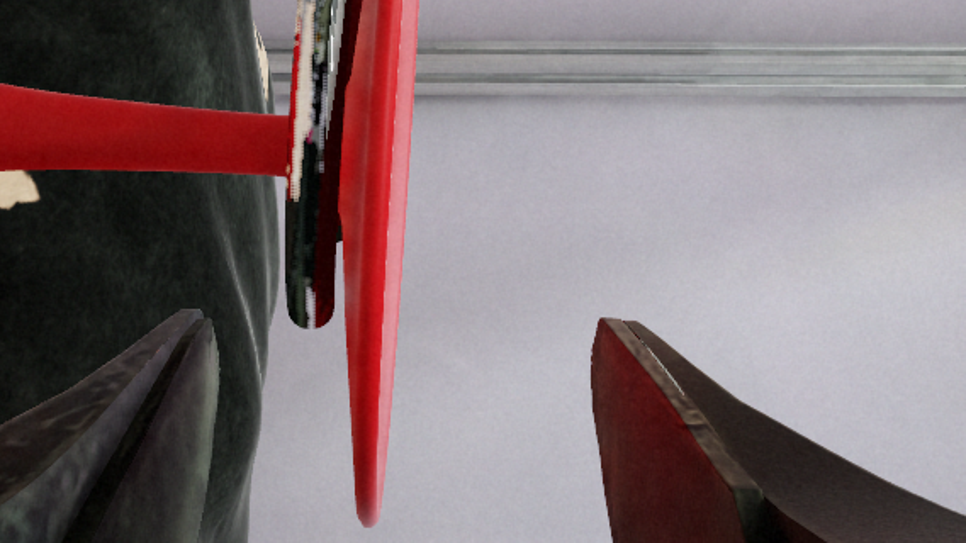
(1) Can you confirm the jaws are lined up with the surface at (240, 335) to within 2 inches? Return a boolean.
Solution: false
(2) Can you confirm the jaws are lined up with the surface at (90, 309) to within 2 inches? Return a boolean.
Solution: false
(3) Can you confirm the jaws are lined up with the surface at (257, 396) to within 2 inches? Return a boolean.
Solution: false
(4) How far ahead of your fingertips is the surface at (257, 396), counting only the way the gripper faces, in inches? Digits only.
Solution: 2
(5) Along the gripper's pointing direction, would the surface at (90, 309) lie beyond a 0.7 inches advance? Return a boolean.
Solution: true
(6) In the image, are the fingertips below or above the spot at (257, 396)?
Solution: above
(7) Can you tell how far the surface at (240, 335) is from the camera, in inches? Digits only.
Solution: 11
